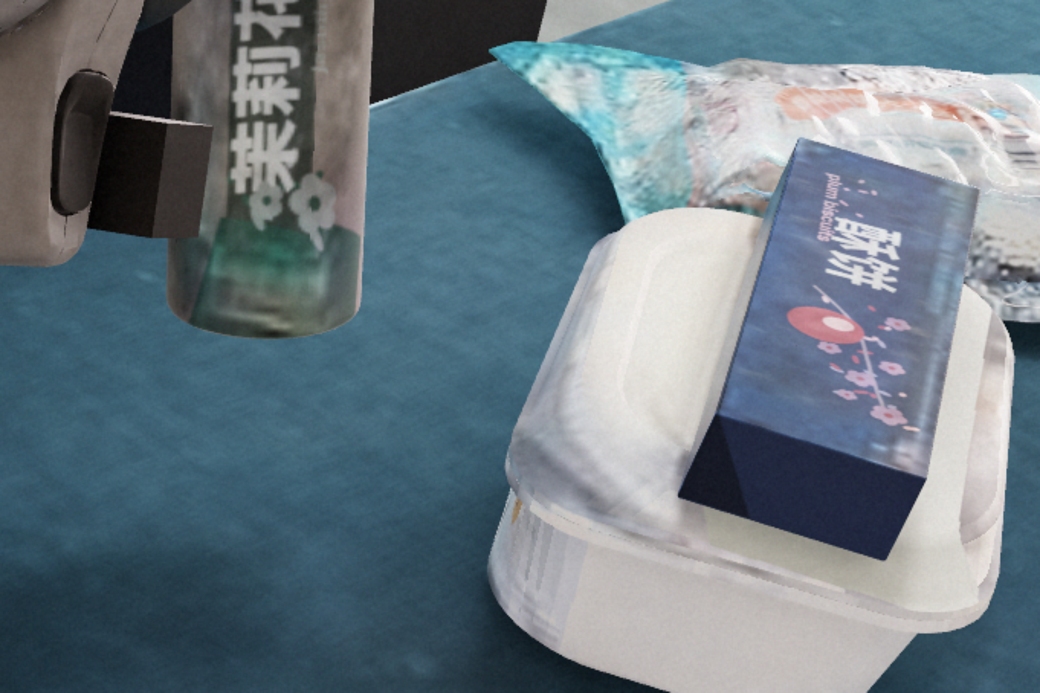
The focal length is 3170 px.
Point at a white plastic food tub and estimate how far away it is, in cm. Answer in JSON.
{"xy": [584, 574], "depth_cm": 86.9}
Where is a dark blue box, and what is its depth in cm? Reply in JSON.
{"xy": [860, 342], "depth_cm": 87.8}
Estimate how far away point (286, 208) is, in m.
0.835
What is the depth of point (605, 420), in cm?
86.3
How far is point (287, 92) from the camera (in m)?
0.827
